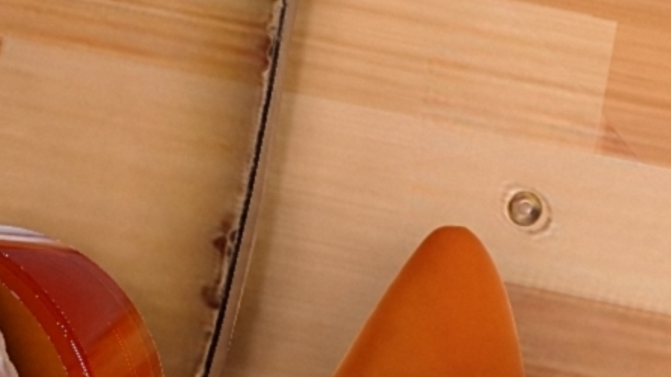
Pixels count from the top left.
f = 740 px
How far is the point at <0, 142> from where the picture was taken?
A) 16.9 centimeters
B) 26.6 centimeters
A
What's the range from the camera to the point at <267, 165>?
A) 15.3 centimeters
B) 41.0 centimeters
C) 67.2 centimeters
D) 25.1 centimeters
A
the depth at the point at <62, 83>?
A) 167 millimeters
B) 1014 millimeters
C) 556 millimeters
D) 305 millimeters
A
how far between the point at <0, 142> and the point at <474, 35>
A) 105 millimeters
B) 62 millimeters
A
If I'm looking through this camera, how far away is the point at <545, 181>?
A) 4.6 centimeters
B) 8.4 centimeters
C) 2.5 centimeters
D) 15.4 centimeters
D
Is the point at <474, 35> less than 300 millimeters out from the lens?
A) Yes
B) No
A
